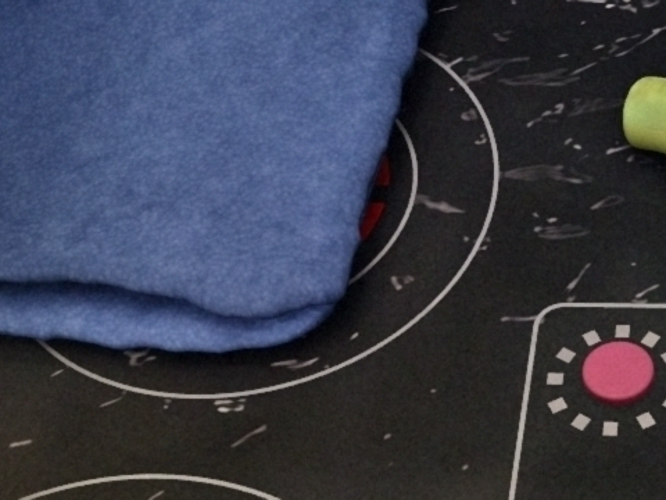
### How far is it from the point at (244, 120) over to the point at (328, 268)? Give it in cm.
3.8 cm

### How far is the point at (319, 65) away from the point at (393, 267)? Give it in cm.
4.0 cm

### Depth reading at the point at (232, 22)? Give it in cm.
35.7 cm

### What's the camera's distance to the point at (199, 217)? Give it in cm.
32.8 cm

### Give the 3D distance separating the point at (68, 347) and the point at (199, 217). Give it in cm.
3.3 cm

### Give the depth of the point at (328, 268) relative to the camera. Give it in cm.
31.8 cm

### What is the distance between the camera and the point at (393, 267)? Give it in cm.
33.3 cm

